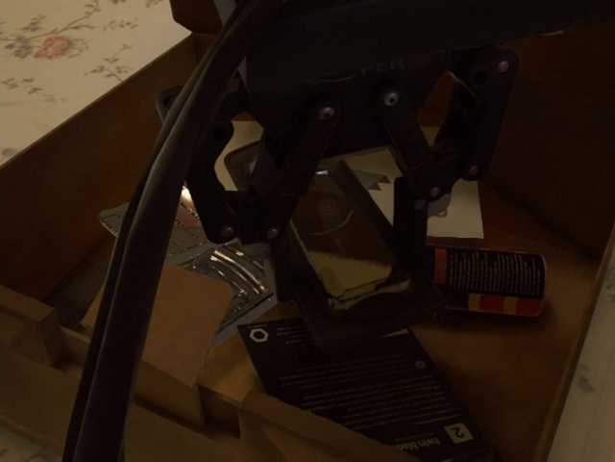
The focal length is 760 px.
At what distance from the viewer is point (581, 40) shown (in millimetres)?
467

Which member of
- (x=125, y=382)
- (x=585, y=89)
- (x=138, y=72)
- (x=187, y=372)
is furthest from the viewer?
(x=585, y=89)

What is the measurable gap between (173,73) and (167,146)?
1.281 feet

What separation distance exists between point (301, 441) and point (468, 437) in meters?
0.117

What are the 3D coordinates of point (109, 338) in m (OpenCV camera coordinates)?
(-0.022, 0.012, 0.083)

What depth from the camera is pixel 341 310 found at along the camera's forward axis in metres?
0.320

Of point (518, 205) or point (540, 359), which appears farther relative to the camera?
point (518, 205)

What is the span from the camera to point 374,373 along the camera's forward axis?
36.4 cm

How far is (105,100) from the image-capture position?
43.2 cm

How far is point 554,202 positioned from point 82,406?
0.420 meters

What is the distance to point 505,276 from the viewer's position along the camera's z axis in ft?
1.307

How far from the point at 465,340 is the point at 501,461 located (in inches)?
3.45

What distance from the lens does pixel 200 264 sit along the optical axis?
41.2 centimetres

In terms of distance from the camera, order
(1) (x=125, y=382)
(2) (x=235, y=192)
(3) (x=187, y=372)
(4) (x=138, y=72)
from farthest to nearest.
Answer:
(4) (x=138, y=72)
(2) (x=235, y=192)
(3) (x=187, y=372)
(1) (x=125, y=382)

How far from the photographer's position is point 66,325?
1.300ft

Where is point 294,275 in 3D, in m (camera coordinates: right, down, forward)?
(-0.006, 0.020, 0.343)

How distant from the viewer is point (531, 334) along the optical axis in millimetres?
409

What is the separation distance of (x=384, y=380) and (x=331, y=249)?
0.070m

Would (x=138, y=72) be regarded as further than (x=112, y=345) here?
Yes

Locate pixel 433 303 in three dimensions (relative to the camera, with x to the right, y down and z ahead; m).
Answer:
(0.054, 0.031, 0.324)

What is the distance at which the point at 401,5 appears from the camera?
0.547 feet

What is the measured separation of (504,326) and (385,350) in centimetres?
7.8

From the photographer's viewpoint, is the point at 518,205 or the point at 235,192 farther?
the point at 518,205
